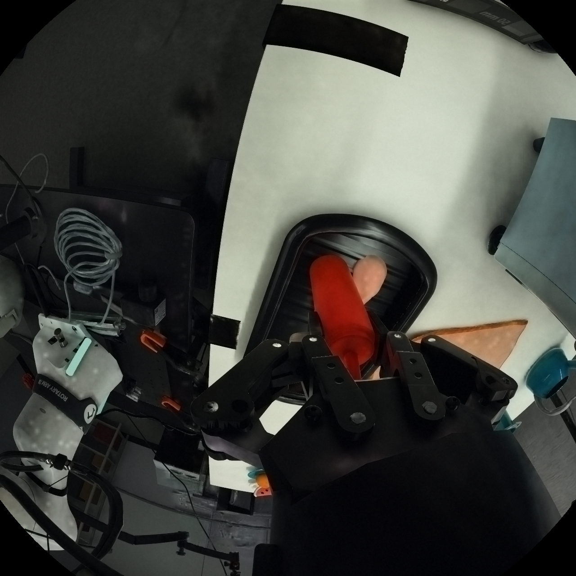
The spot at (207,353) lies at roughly 1429 millimetres from the camera.
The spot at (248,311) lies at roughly 268 millimetres from the camera.
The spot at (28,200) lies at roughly 224 millimetres from the camera.
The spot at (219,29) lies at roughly 548 millimetres from the camera.
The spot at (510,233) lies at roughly 165 millimetres from the camera.
